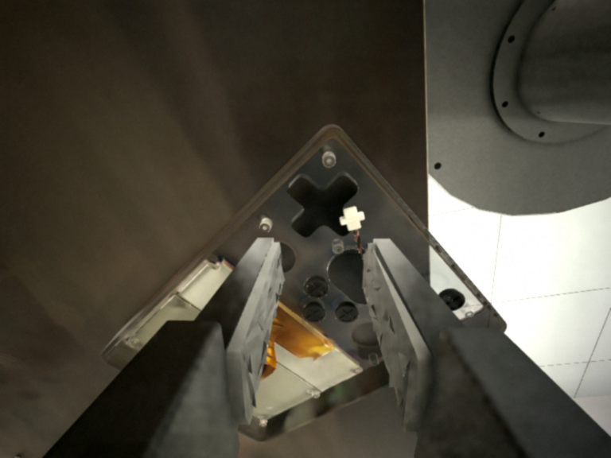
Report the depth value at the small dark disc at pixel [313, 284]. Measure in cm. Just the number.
8.5

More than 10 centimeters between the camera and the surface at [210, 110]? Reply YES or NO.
NO

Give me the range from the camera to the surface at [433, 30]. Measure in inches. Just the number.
14.9

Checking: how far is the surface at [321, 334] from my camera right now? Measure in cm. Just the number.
10.0

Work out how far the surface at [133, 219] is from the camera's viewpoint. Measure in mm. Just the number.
83

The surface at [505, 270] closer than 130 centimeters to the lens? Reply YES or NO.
YES

